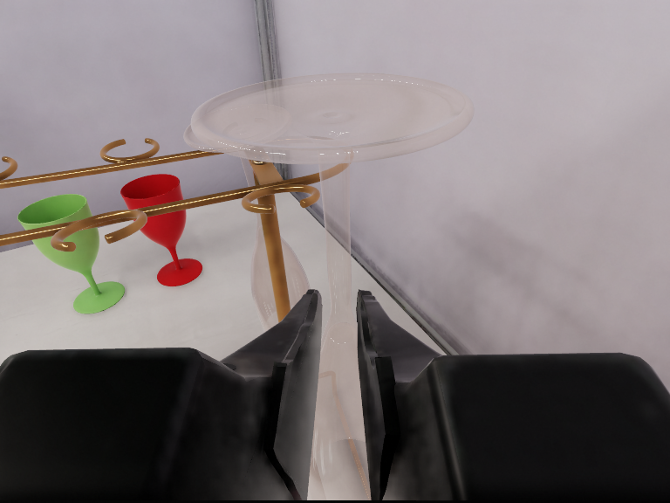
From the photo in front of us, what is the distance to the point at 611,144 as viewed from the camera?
30.6cm

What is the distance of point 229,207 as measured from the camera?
0.86 meters

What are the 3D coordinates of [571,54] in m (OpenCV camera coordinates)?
(0.189, -0.157, 0.312)

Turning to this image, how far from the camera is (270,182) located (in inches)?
7.44

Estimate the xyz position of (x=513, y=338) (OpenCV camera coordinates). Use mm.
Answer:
(214, 104, 468)

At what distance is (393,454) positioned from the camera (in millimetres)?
65

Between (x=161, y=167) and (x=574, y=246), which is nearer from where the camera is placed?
(x=574, y=246)

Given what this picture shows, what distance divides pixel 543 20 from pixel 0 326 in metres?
0.79

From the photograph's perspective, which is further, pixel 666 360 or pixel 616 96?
pixel 666 360

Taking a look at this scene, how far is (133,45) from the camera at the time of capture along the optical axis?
0.75 meters

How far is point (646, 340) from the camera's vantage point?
12.89 inches

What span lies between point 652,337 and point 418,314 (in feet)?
1.07

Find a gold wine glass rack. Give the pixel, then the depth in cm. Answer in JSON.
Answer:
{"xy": [268, 184], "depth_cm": 18.8}

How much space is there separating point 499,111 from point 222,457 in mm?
422

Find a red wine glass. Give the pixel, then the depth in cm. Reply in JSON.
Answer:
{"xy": [164, 227], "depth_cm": 58.6}

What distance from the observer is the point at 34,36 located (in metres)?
0.68

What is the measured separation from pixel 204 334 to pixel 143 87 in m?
0.54

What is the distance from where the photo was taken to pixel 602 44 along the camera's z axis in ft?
0.95
